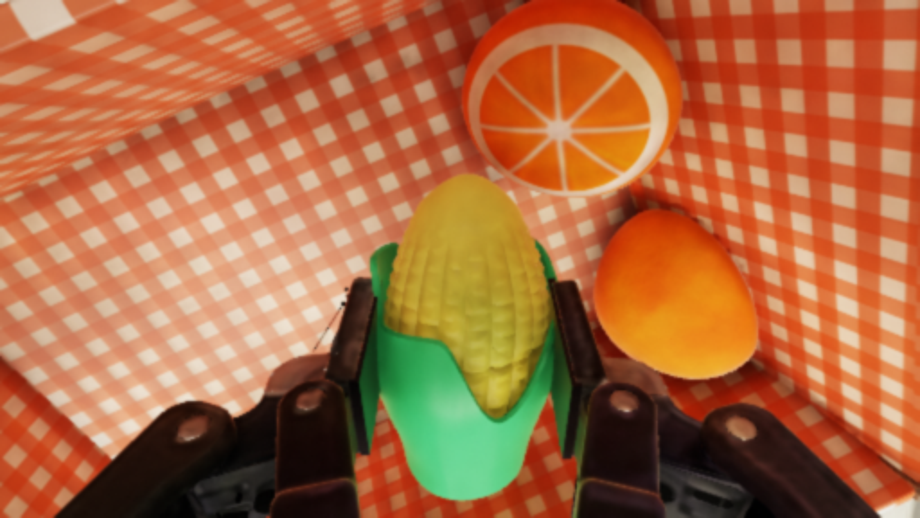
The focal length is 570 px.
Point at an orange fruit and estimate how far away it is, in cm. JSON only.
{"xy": [708, 312], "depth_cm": 16.2}
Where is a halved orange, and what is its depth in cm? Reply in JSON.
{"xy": [529, 96], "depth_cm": 14.1}
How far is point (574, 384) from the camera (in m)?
0.109
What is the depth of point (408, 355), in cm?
12.2
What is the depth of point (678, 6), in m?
0.133
